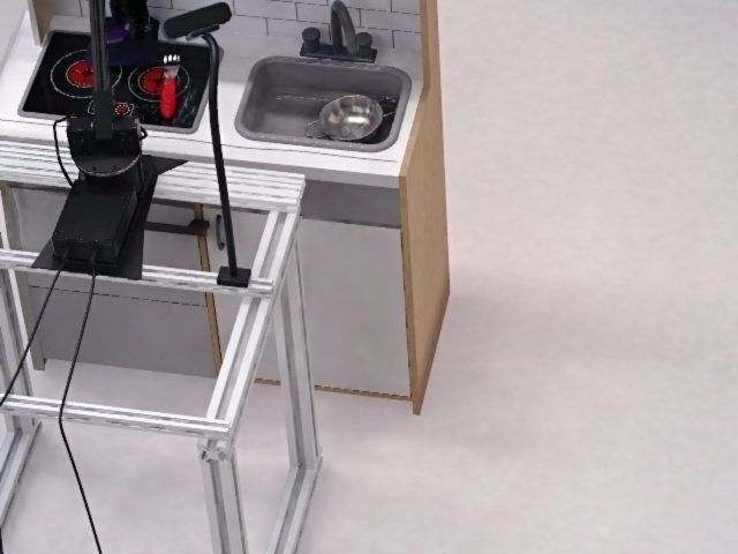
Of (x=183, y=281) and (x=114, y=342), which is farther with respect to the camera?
(x=114, y=342)

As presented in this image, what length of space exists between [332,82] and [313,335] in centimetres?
40.1

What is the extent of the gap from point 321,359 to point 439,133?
40.0 centimetres

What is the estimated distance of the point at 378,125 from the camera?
4427mm

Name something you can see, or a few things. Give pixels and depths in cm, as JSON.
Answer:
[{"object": "silver metal pan", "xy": [356, 125], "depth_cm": 445.3}]

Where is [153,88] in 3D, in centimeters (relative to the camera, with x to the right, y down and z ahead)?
(-32.2, -28.3, 444.9)

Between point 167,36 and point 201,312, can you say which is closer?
point 167,36

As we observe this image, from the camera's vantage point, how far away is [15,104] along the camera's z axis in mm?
4446

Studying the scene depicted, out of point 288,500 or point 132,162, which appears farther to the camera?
point 288,500

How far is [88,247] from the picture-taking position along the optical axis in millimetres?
4092

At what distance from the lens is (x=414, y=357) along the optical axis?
458.5cm

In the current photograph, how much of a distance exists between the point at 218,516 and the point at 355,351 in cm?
62.1

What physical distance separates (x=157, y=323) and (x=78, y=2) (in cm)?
51.5

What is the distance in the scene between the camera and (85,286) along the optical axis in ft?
15.15

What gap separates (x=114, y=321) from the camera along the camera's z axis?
4.67 meters

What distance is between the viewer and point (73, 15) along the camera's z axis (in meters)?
4.58

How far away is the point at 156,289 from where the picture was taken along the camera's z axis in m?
4.59

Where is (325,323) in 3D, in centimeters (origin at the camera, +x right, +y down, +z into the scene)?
(-6.7, 7.2, 456.9)
